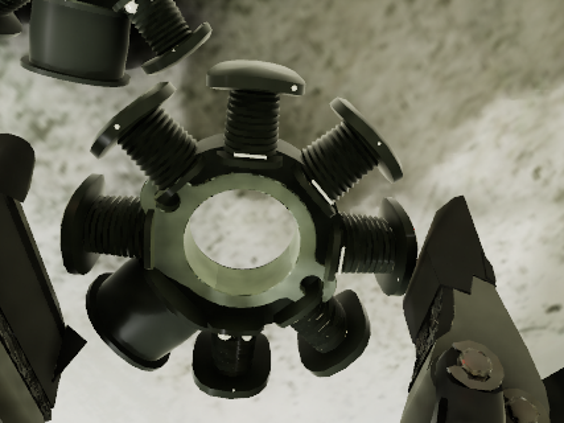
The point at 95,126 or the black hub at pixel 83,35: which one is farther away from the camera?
point at 95,126
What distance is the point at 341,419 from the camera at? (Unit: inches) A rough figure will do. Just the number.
9
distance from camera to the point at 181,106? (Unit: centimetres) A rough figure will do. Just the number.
17
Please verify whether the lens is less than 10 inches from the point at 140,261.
yes
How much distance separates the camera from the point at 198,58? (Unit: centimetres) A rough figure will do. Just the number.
16
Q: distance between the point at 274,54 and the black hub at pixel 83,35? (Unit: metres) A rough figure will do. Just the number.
0.06
